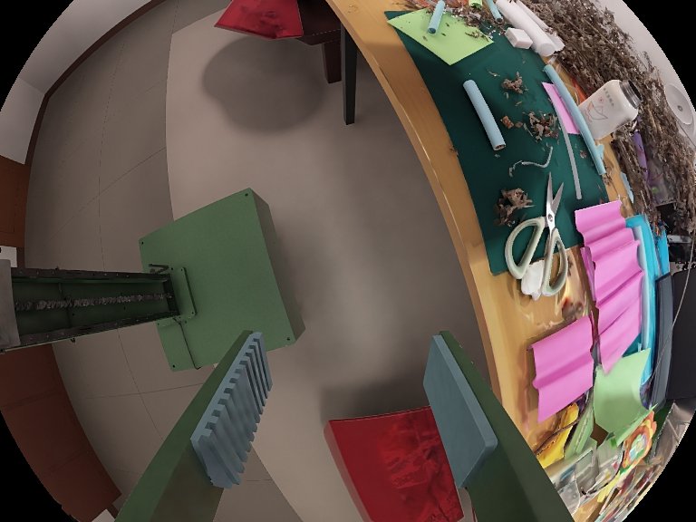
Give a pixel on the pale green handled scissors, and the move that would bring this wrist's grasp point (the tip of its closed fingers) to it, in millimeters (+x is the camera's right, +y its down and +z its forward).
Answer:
[517,272], offset (197, -22, 172)

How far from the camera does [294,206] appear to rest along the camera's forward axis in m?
1.03

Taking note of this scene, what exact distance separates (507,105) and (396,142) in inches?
32.04

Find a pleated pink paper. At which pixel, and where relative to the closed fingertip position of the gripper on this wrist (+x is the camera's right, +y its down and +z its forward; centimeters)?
(623, 306), offset (43.1, 3.6, 15.2)

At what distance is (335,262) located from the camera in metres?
1.01

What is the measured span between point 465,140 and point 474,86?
0.09m

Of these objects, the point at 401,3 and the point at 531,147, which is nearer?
the point at 531,147

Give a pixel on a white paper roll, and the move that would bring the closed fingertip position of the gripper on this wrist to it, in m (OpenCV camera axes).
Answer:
(538, 37), offset (0.356, -0.452, 0.176)

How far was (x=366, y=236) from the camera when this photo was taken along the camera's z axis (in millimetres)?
1019

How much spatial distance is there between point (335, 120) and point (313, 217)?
464 mm

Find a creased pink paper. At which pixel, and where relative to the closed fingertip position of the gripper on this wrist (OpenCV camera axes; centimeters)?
(554, 362), offset (26.4, 9.5, 15.6)

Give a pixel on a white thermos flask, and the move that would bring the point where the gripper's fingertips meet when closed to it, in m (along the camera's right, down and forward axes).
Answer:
[597, 112], offset (0.415, -0.281, 0.152)

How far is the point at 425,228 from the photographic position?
102.1 centimetres

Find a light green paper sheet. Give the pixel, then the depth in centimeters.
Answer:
[607, 396], 22.1 centimeters

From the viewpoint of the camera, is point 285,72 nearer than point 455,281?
No

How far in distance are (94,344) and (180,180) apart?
3.791 feet

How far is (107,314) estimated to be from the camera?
43.1 centimetres

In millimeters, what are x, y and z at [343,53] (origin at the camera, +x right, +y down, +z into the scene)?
(-13, -636, 626)

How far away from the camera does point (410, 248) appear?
40.00 inches

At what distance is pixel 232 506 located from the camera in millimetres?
931

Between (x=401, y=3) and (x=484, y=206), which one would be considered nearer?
(x=484, y=206)

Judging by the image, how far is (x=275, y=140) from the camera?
1047 mm

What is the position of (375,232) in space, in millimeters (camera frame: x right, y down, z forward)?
(109, -112, 1020)
